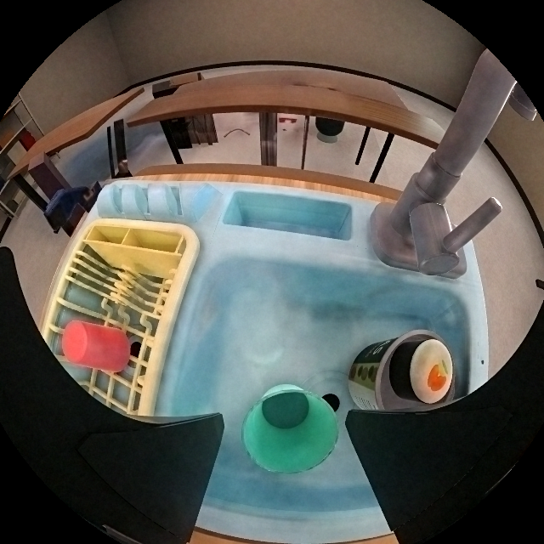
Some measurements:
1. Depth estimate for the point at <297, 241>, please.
14.1 centimeters from the camera.
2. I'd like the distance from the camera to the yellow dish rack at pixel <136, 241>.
It's 15.3 centimeters away.
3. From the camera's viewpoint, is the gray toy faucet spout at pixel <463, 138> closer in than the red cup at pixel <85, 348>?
yes
